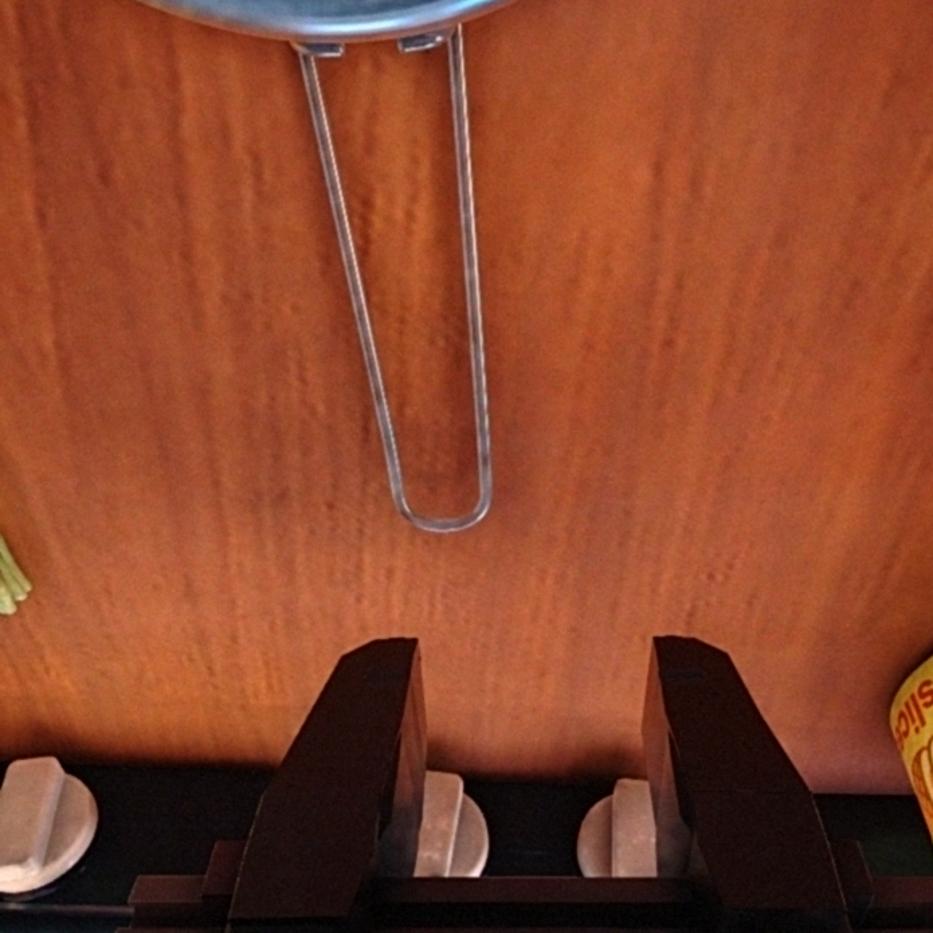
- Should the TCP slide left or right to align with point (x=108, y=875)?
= left
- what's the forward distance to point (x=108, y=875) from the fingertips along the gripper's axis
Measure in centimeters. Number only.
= 1.2
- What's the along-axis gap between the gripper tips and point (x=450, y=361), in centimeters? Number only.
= 2.7
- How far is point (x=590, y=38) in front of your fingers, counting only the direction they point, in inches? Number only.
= 0.8
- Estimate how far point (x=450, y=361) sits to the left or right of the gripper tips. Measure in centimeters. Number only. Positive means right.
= -1.3
